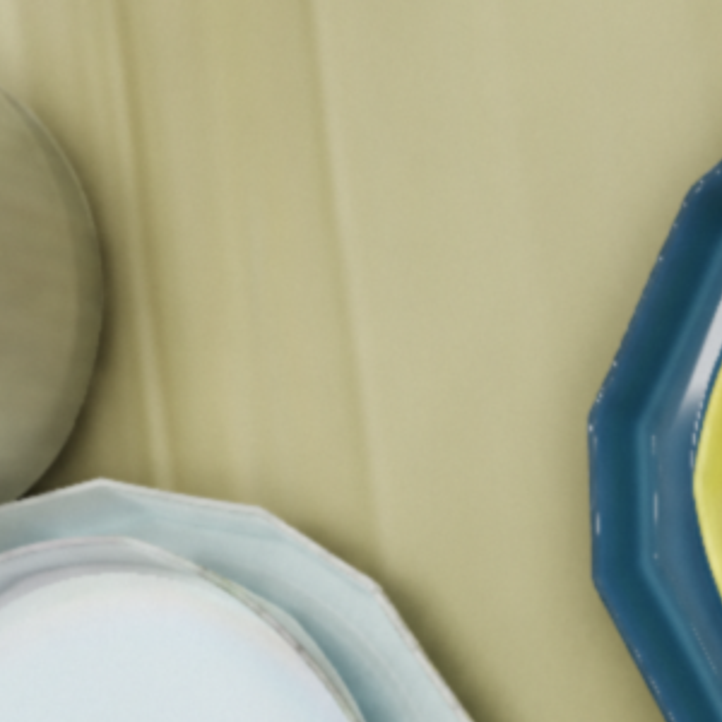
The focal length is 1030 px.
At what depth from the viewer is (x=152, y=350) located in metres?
0.208

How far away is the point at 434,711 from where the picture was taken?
0.177 metres

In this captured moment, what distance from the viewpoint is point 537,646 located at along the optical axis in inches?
6.93

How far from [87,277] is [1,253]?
0.026 m

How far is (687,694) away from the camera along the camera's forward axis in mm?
155

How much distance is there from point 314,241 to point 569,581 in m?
0.079

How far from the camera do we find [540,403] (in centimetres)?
18.2

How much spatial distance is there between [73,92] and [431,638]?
0.131 meters

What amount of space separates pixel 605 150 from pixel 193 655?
0.373 feet

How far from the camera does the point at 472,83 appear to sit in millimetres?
193

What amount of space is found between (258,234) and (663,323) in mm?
80

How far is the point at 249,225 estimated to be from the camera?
8.04 inches

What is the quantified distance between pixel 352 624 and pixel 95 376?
0.073m

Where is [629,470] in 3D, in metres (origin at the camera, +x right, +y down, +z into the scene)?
(0.044, 0.018, 0.165)

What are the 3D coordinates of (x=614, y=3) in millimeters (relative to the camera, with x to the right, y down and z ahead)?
(44, -60, 187)

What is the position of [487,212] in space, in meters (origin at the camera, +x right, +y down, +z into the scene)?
(0.023, -0.026, 0.189)

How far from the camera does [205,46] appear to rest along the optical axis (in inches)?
8.34

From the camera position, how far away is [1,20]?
0.228m
